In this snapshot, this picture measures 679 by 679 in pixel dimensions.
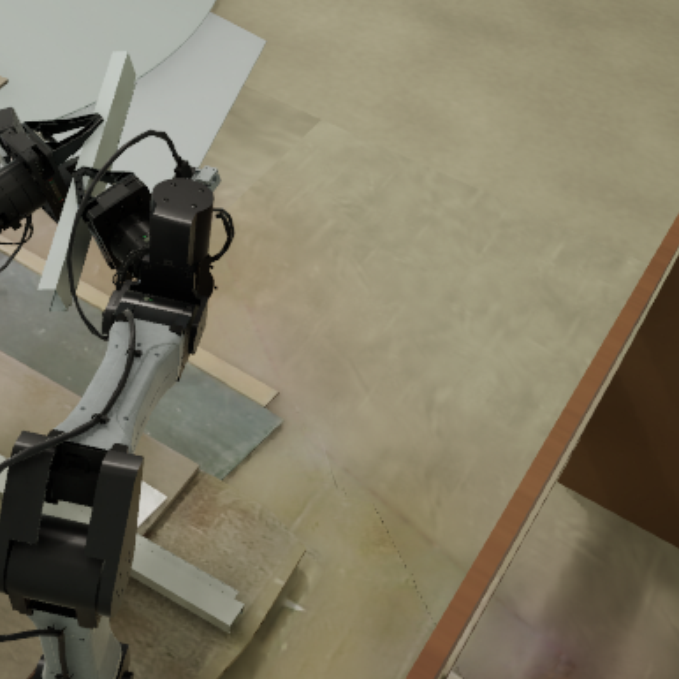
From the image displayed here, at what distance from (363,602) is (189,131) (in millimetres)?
949

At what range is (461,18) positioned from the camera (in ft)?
7.340

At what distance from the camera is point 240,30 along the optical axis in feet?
6.773

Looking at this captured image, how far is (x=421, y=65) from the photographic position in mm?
2082

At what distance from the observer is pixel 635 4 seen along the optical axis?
7.865 feet

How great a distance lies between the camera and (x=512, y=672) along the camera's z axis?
120.6 cm

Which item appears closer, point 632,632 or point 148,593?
point 148,593

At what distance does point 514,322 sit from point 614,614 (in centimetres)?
50.0

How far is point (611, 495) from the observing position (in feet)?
4.496

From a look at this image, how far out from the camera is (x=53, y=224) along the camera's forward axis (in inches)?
63.24

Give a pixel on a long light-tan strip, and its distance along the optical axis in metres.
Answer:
[245,386], 1.434 metres

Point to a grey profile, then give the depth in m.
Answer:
(106, 141), 1.099 m

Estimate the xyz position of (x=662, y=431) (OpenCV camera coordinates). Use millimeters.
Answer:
(394, 113, 1260)

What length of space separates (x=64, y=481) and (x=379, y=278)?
95.8 centimetres

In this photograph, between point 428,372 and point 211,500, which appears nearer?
point 211,500

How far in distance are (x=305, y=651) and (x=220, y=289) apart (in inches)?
23.64

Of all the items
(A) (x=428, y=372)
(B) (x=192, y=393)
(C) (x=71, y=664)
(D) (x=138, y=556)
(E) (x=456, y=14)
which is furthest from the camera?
(E) (x=456, y=14)

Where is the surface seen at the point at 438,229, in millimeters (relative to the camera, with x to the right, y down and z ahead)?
(168, -187, 1738)

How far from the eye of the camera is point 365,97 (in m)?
1.976
